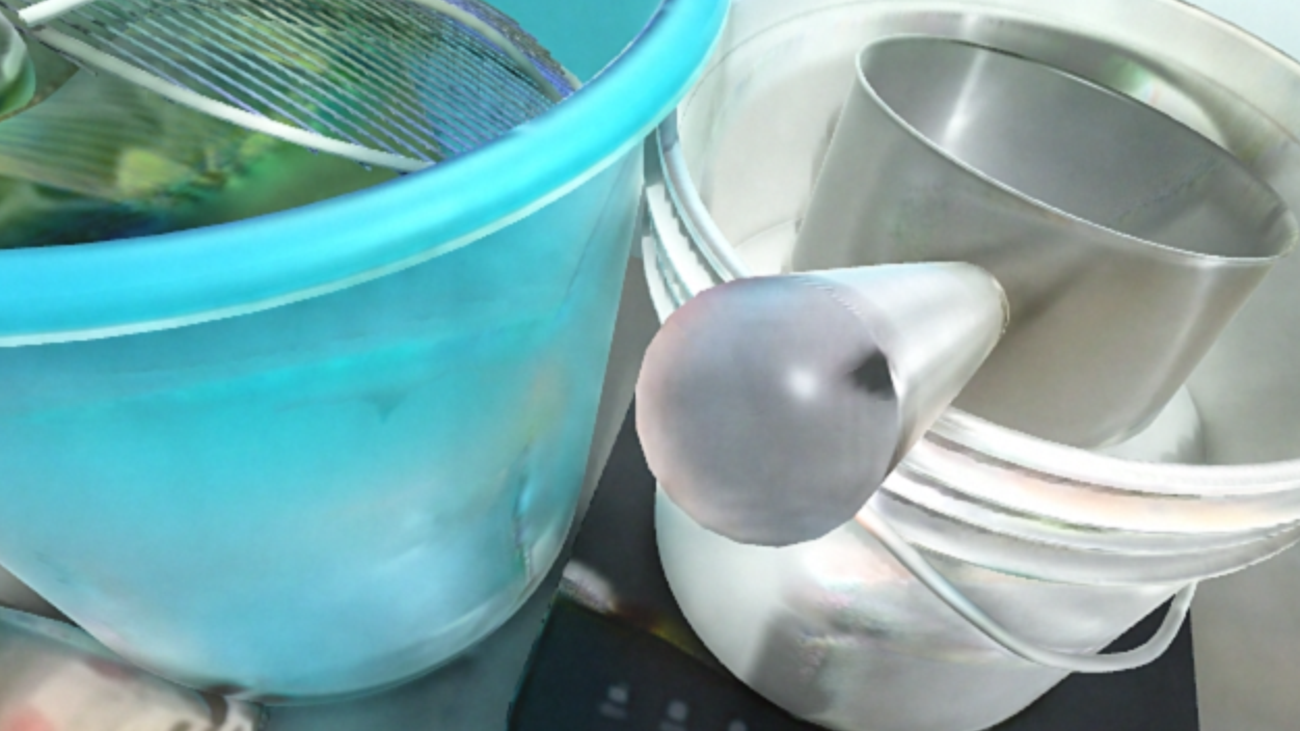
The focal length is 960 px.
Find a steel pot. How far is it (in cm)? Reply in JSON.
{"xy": [993, 250], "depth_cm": 27.8}
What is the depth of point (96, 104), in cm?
38.1
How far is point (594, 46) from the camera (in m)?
0.390
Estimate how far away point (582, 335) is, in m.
0.322
